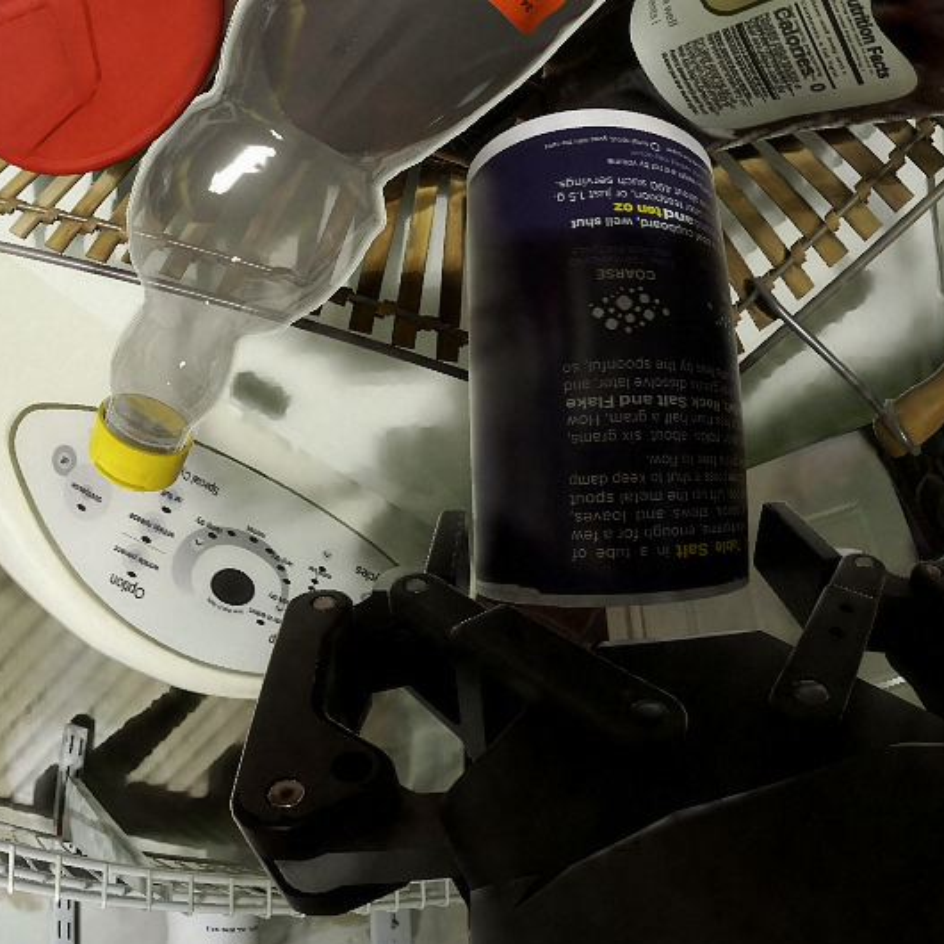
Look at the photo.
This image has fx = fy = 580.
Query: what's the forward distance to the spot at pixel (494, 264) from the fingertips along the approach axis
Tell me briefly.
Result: About 0.9 centimeters.
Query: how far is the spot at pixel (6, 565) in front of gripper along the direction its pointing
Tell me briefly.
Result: 8.7 centimeters or so.
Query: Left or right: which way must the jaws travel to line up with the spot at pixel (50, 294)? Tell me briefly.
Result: Confirmed: left.
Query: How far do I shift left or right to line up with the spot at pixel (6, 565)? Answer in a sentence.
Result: That's 36.2 centimeters to the left.
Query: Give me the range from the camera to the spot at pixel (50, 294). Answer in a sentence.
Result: Its depth is about 23.9 centimeters.
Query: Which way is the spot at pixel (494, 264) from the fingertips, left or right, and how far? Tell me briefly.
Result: Close to 3.4 centimeters to the left.
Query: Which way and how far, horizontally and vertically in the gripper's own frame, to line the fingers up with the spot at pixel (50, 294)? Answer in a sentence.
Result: The gripper should go 29.8 centimeters to the left and 9.0 centimeters up.
